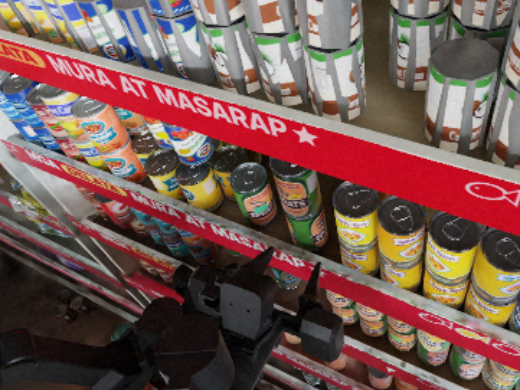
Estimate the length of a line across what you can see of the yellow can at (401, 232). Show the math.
Real size: about 5.0 cm
Edge pixels: (377, 232), (423, 232)
Size in pixels = 423 - 377 = 46 px
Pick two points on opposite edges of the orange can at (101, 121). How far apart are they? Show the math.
Real size: about 5.2 cm
Edge pixels: (85, 133), (116, 112)
Size in pixels = sqrt((116 - 85)^2 + (133 - 112)^2) = 37 px
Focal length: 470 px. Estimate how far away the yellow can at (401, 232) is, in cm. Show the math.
Distance from the camera = focal length * real size / size in pixels = 470 * 5.0 / 46 = 51.1 cm
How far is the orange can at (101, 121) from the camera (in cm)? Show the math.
Distance from the camera = focal length * real size / size in pixels = 470 * 5.2 / 37 = 66.1 cm
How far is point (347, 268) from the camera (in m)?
0.604
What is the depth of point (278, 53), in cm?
41.2
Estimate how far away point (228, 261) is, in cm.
96.9
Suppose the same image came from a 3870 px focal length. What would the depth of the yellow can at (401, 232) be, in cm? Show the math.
Distance from the camera = focal length * real size / size in pixels = 3870 * 5.0 / 46 = 420.7 cm
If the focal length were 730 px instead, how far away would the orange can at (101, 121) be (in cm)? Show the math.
Distance from the camera = focal length * real size / size in pixels = 730 * 5.2 / 37 = 102.6 cm
